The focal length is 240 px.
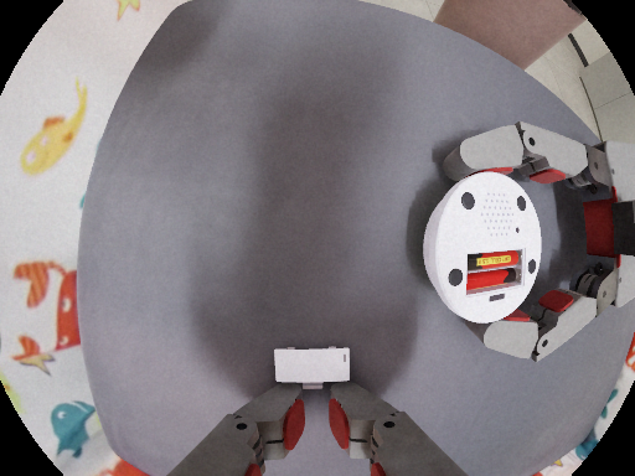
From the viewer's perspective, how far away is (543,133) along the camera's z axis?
0.318 ft

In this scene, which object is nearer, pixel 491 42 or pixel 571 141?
pixel 571 141

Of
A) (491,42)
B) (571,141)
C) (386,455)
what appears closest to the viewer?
(386,455)

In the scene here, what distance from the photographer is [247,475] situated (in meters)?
0.060

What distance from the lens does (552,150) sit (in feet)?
0.315

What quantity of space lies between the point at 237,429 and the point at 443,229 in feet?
0.476

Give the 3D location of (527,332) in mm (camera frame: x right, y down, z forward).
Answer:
(137, 62, 105)

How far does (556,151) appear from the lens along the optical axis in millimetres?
95

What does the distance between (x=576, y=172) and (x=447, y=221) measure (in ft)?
0.400

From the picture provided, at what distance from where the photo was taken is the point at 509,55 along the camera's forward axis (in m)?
0.165

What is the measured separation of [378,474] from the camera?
2.40 inches

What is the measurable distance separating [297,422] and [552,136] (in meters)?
0.251

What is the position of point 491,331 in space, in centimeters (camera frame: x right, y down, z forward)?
(10.6, 5.7, 11.1)

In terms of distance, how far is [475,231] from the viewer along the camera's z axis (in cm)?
10.8

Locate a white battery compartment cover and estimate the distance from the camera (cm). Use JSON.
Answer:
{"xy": [304, 361], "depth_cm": 14.6}

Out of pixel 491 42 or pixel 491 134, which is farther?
pixel 491 42

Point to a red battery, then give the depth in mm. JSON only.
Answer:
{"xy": [475, 280], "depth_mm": 112}

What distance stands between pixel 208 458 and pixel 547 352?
0.212m

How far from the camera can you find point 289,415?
10.9 centimetres
